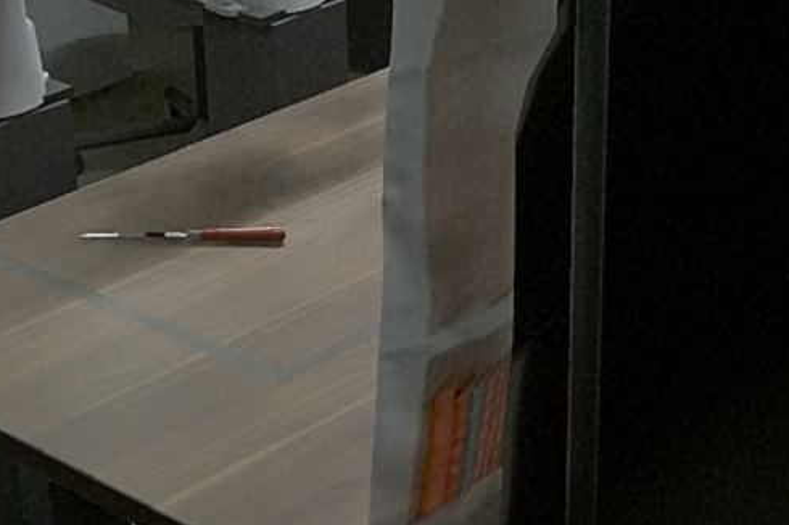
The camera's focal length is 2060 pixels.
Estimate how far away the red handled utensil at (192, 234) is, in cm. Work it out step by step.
True size ~ 21.0 cm
Edges: (86, 234), (285, 234)
Apparent size = 285 - 86 = 199 px
Distance from the camera = focal length * true size / apparent size = 2060 * 21.0 / 199 = 217.4 cm
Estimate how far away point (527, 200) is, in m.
1.476
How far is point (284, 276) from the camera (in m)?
2.025
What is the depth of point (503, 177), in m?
1.473
